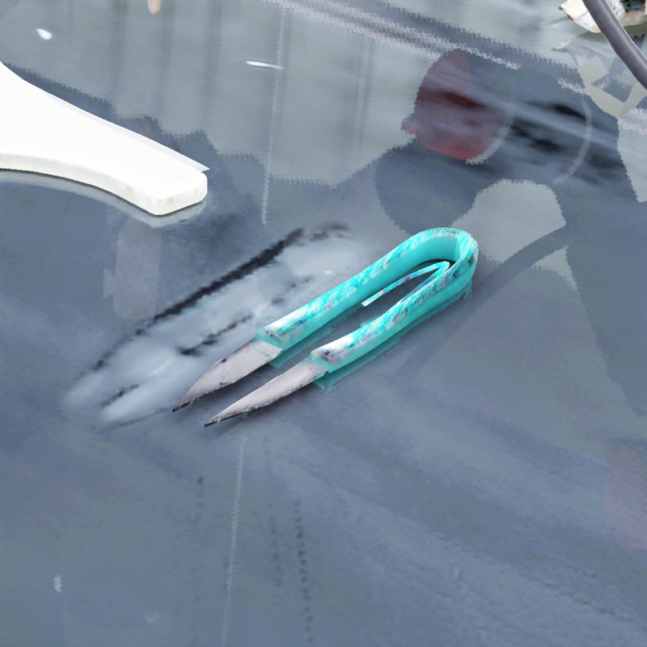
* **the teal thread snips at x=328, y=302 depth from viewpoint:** 475 millimetres
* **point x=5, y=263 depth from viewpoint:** 489 millimetres
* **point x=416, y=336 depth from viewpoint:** 478 millimetres
